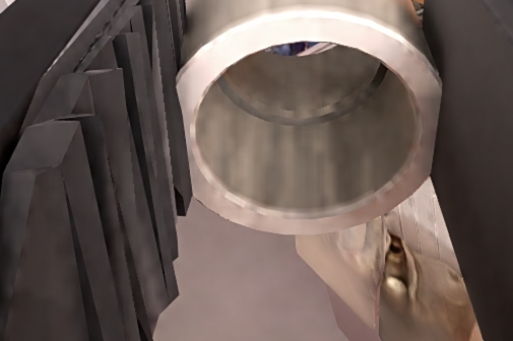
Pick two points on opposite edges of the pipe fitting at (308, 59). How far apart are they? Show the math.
Actual size ≈ 2.7 cm
Edges: (175, 80), (427, 42)
Apparent size = √((427 - 175)² + (80 - 42)²) = 255 px
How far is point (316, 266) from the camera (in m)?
0.644
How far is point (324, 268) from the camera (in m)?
0.619
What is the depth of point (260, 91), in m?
0.098
